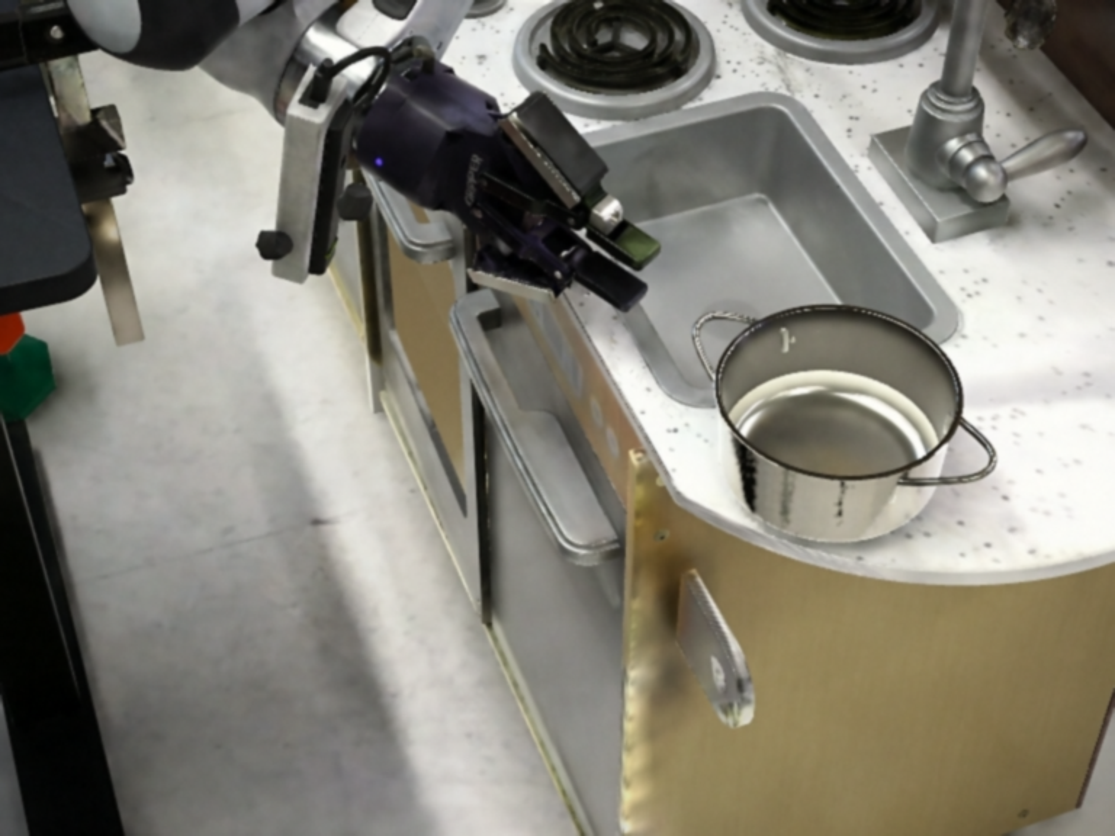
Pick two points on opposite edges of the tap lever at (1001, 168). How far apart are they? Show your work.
Actual size ≈ 7.3 cm
Opposite edges: (950, 177), (1074, 157)
Size in pixels = √((1074 − 950)² + (177 − 157)²) = 126 px
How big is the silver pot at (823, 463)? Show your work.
Actual size ≈ 13.0 cm
Opposite edges: (718, 441), (962, 387)
Size in pixels = √((962 − 718)² + (441 − 387)²) = 250 px
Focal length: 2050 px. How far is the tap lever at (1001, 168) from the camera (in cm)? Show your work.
Distance from the camera = focal length × actual size / size in pixels = 2050 × 7.3 / 126 = 118.8 cm
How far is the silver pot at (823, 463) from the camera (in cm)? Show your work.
Distance from the camera = focal length × actual size / size in pixels = 2050 × 13.0 / 250 = 106.6 cm
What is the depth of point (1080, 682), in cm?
148.4
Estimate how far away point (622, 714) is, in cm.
131.2
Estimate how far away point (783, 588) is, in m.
1.264
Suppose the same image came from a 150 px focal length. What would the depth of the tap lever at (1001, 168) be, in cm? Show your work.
Distance from the camera = focal length × actual size / size in pixels = 150 × 7.3 / 126 = 8.7 cm
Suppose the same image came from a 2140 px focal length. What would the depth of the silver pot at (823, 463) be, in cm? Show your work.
Distance from the camera = focal length × actual size / size in pixels = 2140 × 13.0 / 250 = 111.3 cm
